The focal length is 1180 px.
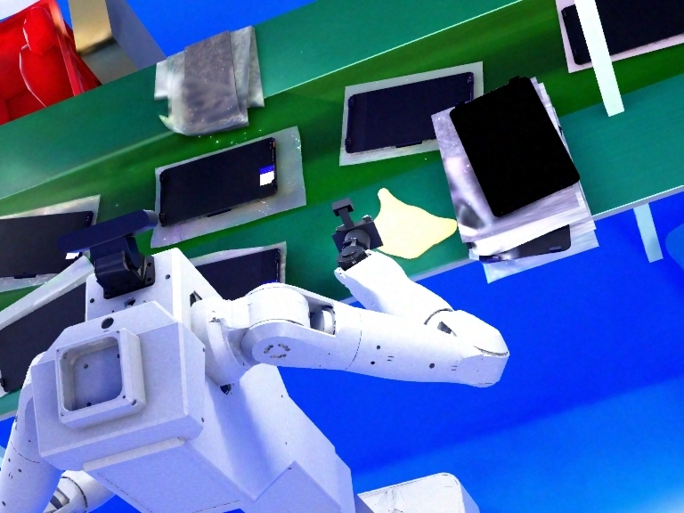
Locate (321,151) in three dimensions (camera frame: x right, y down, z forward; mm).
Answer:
(-52, -274, 3095)

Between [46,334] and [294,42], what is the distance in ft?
3.484

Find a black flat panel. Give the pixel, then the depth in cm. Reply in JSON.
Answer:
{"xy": [232, 176], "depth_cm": 314.5}

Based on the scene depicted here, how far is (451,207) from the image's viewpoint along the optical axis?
2.849 meters

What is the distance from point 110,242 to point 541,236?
3.365 ft

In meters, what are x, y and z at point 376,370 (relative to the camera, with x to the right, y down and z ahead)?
(0.061, 0.202, 2.092)

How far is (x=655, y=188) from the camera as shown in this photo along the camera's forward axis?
2.673m

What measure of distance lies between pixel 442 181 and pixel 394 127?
0.226 m

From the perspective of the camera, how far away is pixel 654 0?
9.669 feet

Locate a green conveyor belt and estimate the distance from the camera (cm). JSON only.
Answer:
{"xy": [319, 121], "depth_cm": 315.5}

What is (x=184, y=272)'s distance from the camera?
2.065 m

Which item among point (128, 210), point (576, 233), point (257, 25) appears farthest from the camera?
point (257, 25)

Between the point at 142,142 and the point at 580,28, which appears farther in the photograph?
the point at 142,142

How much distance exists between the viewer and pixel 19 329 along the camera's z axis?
3128 mm

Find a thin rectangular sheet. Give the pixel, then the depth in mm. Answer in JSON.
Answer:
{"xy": [213, 256], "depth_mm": 2973}

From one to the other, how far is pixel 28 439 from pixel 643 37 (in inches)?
68.39

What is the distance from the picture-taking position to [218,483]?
6.512 ft

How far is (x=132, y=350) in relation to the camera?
183.5 centimetres

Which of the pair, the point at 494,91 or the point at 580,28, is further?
the point at 580,28

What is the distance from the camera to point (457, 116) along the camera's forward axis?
279.9 cm
